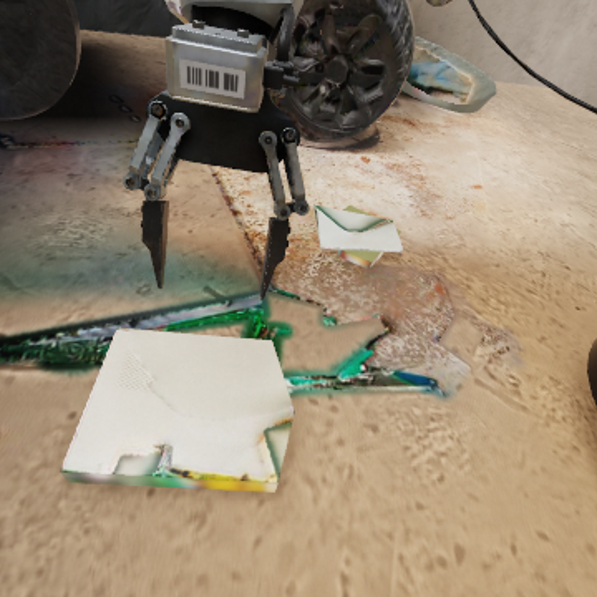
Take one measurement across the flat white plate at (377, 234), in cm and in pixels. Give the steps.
Actual size: about 12.0 cm
Opposite edges: (316, 226), (397, 235)
Size in the image = sqrt((397 - 316)^2 + (235 - 226)^2) = 81 px
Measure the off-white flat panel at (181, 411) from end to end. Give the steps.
Actual size: about 16.6 cm
Opposite edges: (86, 404), (291, 421)
Size in the image = sqrt((291 - 86)^2 + (421 - 404)^2) = 206 px
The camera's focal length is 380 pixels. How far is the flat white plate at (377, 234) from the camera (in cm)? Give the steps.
Distance = focal length * actual size / size in the image = 380 * 12.0 / 81 = 56.3 cm
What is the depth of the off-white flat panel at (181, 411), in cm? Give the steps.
Distance = focal length * actual size / size in the image = 380 * 16.6 / 206 = 30.6 cm
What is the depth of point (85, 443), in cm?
28.3
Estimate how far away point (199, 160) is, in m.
0.234
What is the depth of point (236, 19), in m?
0.205
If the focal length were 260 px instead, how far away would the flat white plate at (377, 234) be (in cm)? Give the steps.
Distance = focal length * actual size / size in the image = 260 * 12.0 / 81 = 38.5 cm
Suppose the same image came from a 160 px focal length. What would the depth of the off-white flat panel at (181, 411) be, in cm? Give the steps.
Distance = focal length * actual size / size in the image = 160 * 16.6 / 206 = 12.9 cm
